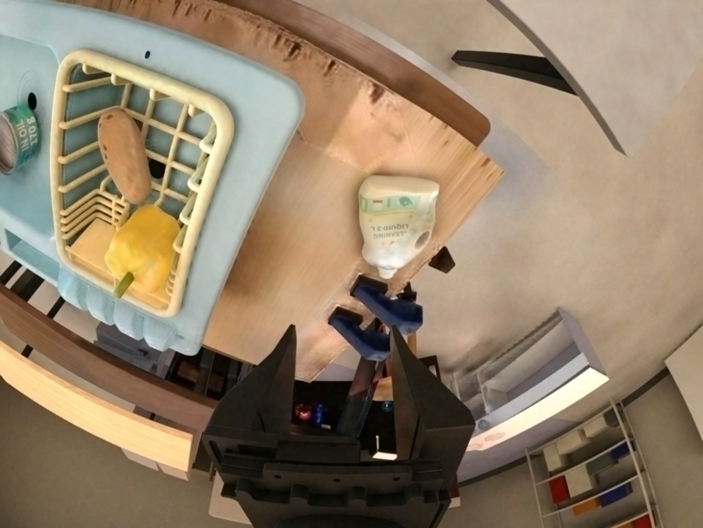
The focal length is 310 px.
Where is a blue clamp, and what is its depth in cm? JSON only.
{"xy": [367, 347], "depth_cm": 31.7}
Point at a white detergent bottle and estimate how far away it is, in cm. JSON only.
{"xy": [402, 212], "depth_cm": 23.4}
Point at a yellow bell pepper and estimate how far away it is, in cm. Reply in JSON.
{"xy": [146, 230], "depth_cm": 18.2}
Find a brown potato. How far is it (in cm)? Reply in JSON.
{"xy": [115, 139], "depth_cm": 15.3}
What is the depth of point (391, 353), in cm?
17.1
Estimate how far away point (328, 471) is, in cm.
8.6
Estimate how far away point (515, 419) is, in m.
1.297
